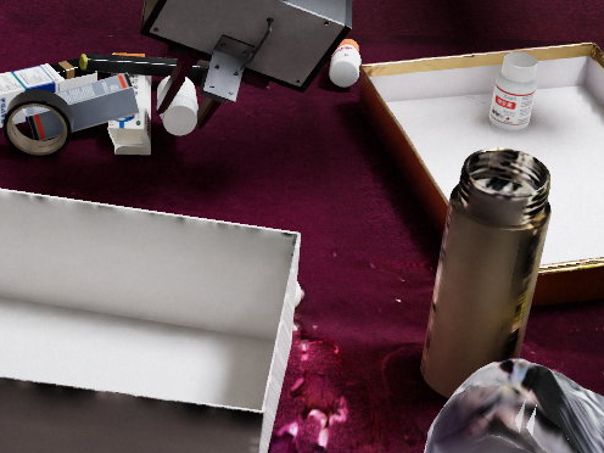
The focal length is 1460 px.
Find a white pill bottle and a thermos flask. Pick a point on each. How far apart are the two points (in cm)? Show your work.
White pill bottle: at (519, 102), depth ~ 129.1 cm
Thermos flask: at (471, 251), depth ~ 94.0 cm
Difference in the image plane ~ 15.7 cm
Depth difference = 129.1 - 94.0 = 35.1 cm
Total distance = sqrt(difference in the image plane**2 + depth difference**2) = sqrt(15.7**2 + 35.1**2) = 38.5 cm
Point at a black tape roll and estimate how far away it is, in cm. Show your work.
Position in the image: (50, 101)
Edge pixels: (4, 117), (71, 130)
Span in the image = sqrt((71 - 4)**2 + (130 - 117)**2) = 68 px
Actual span ~ 5.6 cm
Depth = focal length * actual span / span in the image = 1460 * 5.6 / 68 = 120.2 cm
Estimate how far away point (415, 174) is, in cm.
120.7
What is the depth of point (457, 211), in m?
0.939
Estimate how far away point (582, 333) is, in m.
1.081
